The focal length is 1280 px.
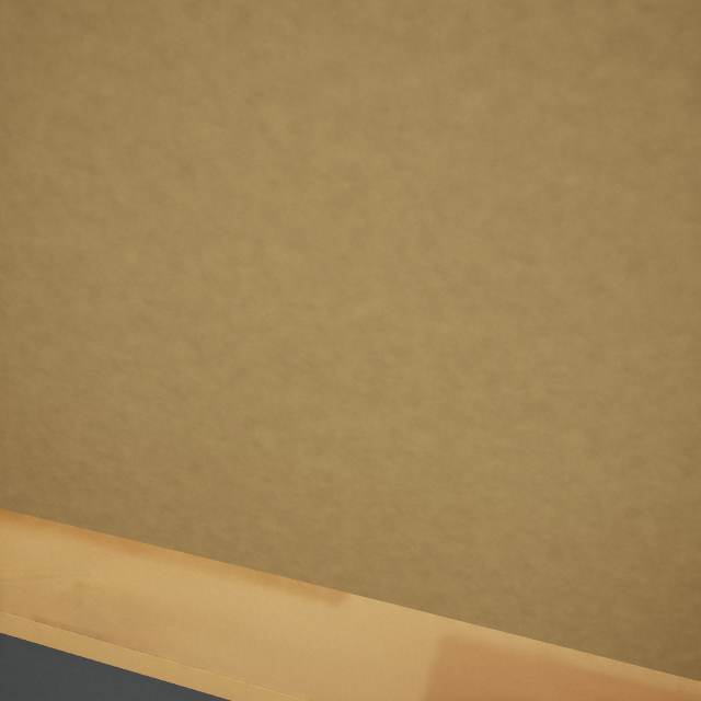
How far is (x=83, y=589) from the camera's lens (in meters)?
0.397

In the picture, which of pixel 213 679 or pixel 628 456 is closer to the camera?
pixel 628 456

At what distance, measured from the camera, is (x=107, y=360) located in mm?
357

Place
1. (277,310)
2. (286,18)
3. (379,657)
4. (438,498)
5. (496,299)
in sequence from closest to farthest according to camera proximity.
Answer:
(286,18)
(496,299)
(277,310)
(438,498)
(379,657)

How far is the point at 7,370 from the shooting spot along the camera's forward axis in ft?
1.215

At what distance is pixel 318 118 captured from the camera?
28.7 centimetres

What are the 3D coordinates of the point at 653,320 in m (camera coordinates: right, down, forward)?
(0.071, -0.007, 0.300)

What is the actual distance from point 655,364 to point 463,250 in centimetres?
5.5

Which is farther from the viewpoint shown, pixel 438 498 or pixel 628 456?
pixel 438 498

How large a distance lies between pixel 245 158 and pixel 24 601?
0.171m

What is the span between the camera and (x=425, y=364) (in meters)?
0.328

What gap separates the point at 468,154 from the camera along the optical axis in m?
0.283

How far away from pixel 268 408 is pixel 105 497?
77 millimetres

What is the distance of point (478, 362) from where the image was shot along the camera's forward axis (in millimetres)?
323

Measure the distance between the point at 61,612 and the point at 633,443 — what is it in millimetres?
181

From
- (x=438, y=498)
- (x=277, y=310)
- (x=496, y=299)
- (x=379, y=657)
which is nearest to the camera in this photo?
(x=496, y=299)

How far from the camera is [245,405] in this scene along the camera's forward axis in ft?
1.168

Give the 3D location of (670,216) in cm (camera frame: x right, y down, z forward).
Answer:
(7.0, -2.9, 28.0)

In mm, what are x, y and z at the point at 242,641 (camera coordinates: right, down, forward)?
(-33, 88, 387)

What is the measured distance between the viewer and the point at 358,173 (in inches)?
11.57

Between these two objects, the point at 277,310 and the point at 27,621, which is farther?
the point at 27,621

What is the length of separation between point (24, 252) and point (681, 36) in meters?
0.177

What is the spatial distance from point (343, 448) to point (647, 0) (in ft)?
0.514
